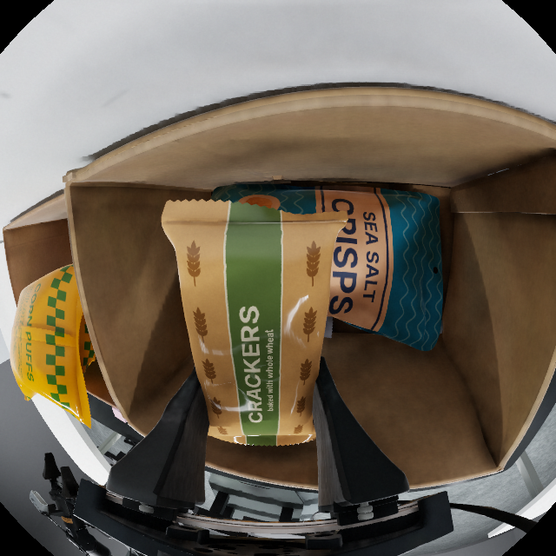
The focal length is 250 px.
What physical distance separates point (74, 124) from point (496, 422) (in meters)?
0.288

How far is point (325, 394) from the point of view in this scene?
9.1cm

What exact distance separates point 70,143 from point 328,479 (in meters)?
0.186

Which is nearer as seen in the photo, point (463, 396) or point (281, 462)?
point (281, 462)

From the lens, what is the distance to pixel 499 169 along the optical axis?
0.344 feet

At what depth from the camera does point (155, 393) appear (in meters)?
0.173

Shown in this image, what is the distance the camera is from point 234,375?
0.090m

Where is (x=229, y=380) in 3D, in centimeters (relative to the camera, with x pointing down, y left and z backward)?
(4.2, 2.0, -9.3)

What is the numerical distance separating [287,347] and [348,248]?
0.113 metres

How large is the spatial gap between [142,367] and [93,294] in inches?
2.91

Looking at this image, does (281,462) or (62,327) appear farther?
(62,327)

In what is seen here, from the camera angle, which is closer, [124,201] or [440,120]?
[440,120]

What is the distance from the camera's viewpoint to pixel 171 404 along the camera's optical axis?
84 mm

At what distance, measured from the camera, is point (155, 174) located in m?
0.130

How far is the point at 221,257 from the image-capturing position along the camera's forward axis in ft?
0.242

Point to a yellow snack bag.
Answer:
(48, 370)

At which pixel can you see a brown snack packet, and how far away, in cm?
(247, 248), 7.4 cm

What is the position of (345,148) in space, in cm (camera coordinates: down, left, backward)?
(-6.8, -3.5, -11.3)

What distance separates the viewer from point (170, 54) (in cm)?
4.2
